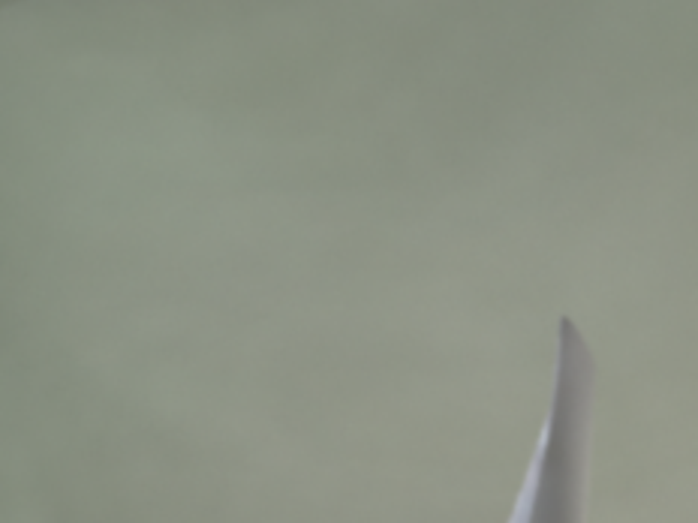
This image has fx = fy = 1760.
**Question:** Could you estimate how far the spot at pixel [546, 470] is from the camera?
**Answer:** 3.4 inches

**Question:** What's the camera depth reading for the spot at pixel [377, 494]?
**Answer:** 15.7 inches

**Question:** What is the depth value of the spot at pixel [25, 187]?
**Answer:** 16.3 inches

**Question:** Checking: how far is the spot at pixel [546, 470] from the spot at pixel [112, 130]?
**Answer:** 13.6 inches

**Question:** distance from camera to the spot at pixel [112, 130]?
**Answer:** 16.6 inches

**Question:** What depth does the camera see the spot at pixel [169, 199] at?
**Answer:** 16.5 inches

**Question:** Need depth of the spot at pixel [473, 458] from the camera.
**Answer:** 15.9 inches

